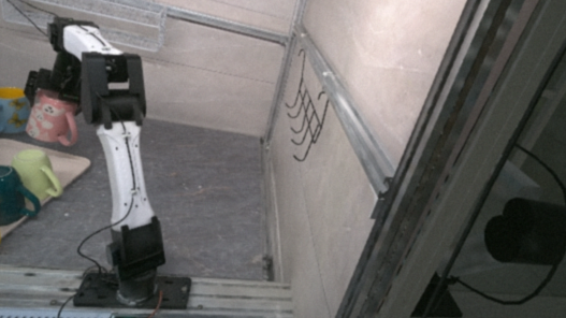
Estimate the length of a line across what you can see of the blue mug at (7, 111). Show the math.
True size ≈ 14.1 cm
Opposite edges: (7, 87), (7, 134)
Apparent size = 134 − 87 = 47 px
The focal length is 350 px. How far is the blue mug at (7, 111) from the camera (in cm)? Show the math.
Distance from the camera = focal length × true size ÷ apparent size = 350 × 14.1 ÷ 47 = 105.0 cm
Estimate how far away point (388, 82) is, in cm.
49.8
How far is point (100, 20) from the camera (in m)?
1.174
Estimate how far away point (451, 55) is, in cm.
30.2
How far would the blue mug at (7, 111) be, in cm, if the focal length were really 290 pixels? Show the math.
Distance from the camera = focal length × true size ÷ apparent size = 290 × 14.1 ÷ 47 = 87.0 cm
